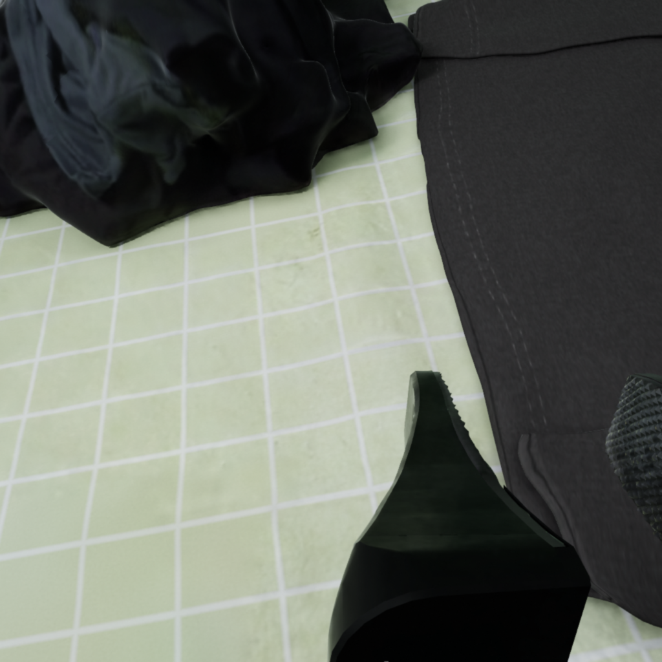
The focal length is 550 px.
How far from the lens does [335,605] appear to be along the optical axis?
5.3 centimetres

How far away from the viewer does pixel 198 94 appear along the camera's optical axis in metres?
0.300

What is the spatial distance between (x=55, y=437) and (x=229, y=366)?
10.2 cm

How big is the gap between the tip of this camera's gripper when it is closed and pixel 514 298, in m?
0.197

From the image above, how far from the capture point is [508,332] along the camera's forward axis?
0.975ft

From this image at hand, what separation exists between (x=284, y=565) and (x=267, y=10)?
12.37 inches

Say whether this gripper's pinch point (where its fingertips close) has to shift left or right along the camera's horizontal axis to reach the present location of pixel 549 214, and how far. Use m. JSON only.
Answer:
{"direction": "right", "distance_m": 0.091}

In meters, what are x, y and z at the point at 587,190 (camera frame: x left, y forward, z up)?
(-0.161, 0.343, 0.088)

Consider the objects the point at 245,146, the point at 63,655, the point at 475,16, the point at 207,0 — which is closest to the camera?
the point at 63,655

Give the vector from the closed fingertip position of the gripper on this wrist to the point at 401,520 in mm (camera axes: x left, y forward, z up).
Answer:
(36, -61, -4)

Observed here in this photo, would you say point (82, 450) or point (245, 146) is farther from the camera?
point (245, 146)

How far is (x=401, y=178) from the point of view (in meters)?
0.383

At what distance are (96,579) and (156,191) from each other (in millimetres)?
234

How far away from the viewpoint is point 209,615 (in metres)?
0.241

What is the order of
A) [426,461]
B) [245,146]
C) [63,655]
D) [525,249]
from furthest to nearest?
1. [245,146]
2. [525,249]
3. [63,655]
4. [426,461]

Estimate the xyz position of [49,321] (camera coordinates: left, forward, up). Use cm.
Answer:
(18.1, 35.1, 0.6)

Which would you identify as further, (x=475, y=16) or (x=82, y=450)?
(x=475, y=16)

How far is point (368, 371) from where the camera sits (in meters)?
0.297

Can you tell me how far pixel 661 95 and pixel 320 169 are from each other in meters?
0.248

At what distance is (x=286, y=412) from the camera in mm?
292

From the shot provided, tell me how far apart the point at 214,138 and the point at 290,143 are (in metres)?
0.050

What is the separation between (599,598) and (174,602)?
0.179 meters

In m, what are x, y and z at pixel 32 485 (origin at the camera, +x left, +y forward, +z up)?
(0.157, 0.288, -0.081)

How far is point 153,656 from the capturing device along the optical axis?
23.5cm

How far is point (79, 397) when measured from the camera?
1.034ft

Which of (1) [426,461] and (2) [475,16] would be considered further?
(2) [475,16]

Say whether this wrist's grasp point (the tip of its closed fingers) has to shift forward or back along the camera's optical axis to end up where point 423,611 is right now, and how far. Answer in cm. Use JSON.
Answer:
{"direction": "back", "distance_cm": 7.5}
